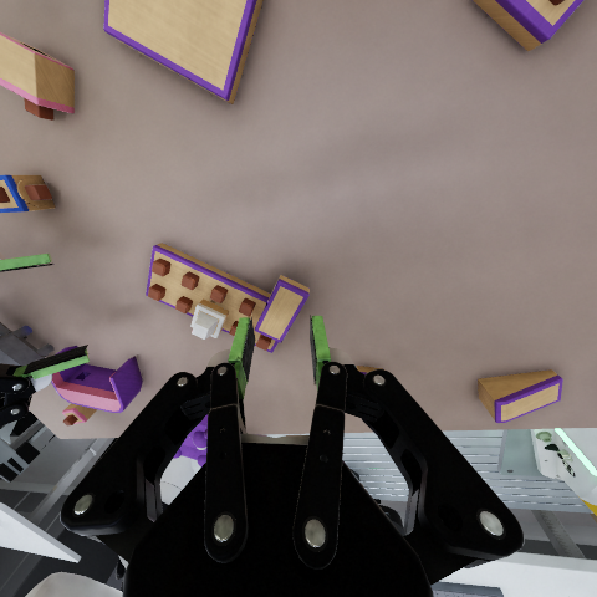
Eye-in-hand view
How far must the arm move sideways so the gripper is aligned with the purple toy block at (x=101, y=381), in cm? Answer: Looks like 26.4 cm left.
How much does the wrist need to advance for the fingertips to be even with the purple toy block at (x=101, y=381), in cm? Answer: That'd be 7.7 cm.
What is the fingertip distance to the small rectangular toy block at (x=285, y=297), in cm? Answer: 6.2 cm.
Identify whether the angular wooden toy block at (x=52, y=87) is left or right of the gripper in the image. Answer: I'm going with left.
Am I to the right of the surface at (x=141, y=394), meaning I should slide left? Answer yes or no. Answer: yes
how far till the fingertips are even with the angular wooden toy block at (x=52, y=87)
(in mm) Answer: 117 mm along the approach axis.
